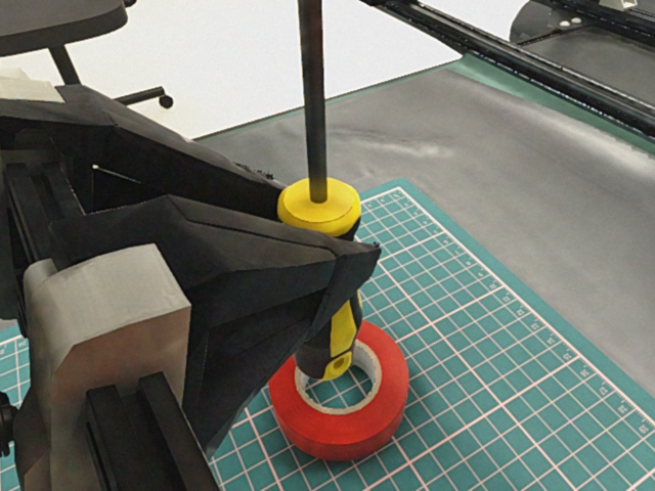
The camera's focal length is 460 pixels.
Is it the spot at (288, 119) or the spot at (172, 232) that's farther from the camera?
the spot at (288, 119)
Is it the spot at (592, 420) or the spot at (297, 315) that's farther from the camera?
the spot at (592, 420)
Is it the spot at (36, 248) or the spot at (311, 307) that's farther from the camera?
the spot at (311, 307)
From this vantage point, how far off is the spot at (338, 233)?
12.0 cm
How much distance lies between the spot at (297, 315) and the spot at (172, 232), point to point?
5.2 cm
